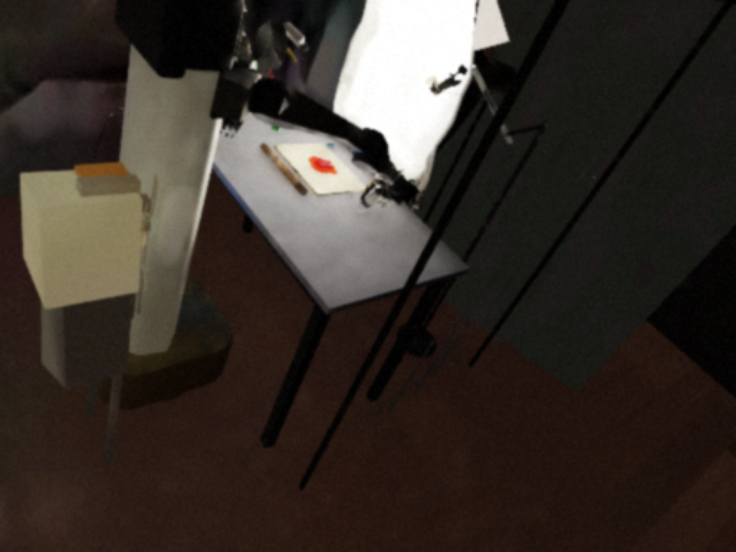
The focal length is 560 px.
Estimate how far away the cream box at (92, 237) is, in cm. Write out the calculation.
Physical size ≈ 25.0 cm
Endpoints: (23, 241), (140, 235)
Size in pixels = √((140 − 23)² + (241 − 235)²) = 117 px
Distance from the camera = focal length × physical size ÷ size in pixels = 560 × 25.0 ÷ 117 = 119.7 cm
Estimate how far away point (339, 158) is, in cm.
212.1
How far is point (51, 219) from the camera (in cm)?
109.8
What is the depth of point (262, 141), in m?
2.014
